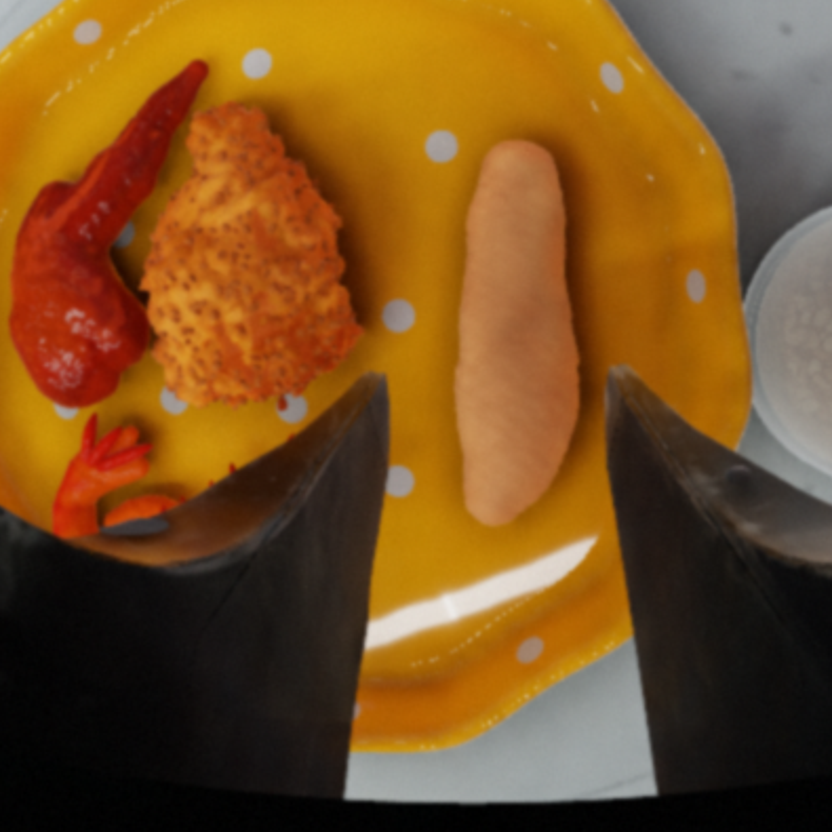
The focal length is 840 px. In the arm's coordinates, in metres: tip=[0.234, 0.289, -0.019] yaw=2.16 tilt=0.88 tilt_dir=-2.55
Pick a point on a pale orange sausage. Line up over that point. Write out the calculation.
Pale orange sausage: pixel (493, 369)
Going straight down, the gripper lands at: (494, 350)
Gap right in the picture ~ -0.001 m
Gap up in the picture ~ -0.004 m
Picture right, in the arm's axes = (cos(yaw), sin(yaw)) = (cos(2.16), sin(2.16)) = (-0.556, 0.831)
Picture up, in the arm's axes = (-sin(yaw), cos(yaw)) = (-0.831, -0.556)
Move = gap right * picture right + gap up * picture up = -0.001 * (-0.556, 0.831) + (-0.004) * (-0.831, -0.556) = (0.004, 0.001) m
Goal = tip + move = (0.234, 0.289) + (0.004, 0.001) = (0.238, 0.290) m
Length of the move = sqrt(0.004**2 + 0.001**2) = 0.004 m
Lined up before the move (within 0.02 m)? 0.004 < 0.02, so yes
